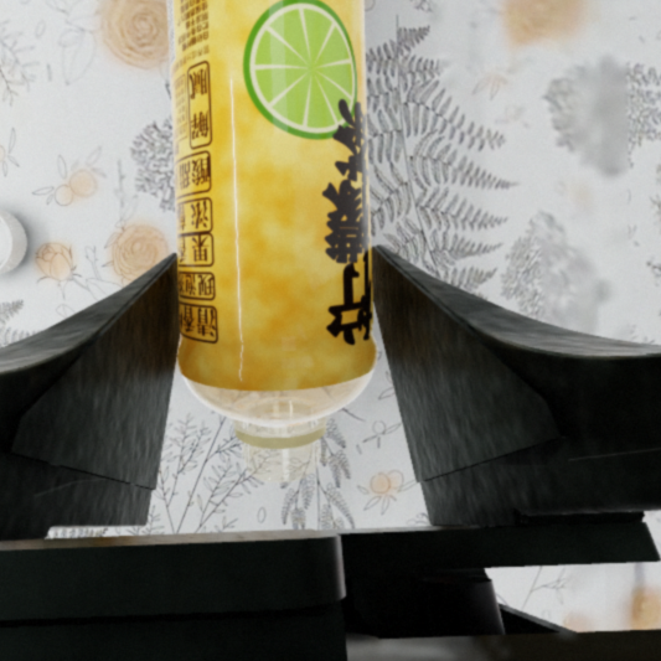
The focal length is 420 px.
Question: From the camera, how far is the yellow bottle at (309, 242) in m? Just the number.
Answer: 0.105

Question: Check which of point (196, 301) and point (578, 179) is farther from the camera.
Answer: point (578, 179)

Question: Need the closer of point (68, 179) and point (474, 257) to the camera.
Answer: point (68, 179)

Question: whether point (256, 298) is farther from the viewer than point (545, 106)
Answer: no

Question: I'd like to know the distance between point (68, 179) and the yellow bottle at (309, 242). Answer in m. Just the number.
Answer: 0.149

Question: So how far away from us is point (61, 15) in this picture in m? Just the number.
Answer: 0.159

